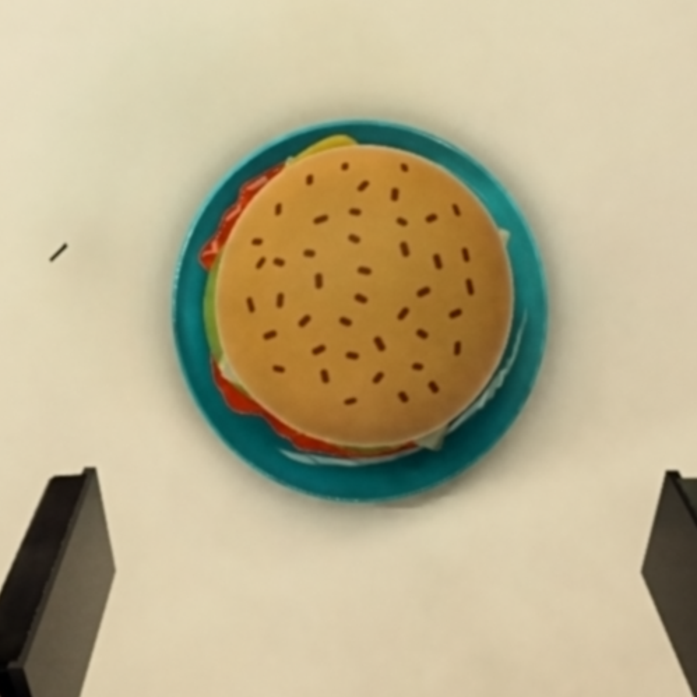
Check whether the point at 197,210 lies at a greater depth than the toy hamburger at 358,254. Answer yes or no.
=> Yes
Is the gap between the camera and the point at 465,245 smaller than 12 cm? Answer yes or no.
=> No
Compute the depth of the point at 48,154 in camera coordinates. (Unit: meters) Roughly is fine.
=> The z-distance from the camera to the point at 48,154 is 0.24 m.
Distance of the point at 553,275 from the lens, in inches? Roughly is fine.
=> From the lens, the point at 553,275 is about 9 in away.
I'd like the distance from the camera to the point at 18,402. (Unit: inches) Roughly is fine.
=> The distance between the lens and the point at 18,402 is 9 in.
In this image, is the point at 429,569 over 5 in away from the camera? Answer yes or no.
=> Yes
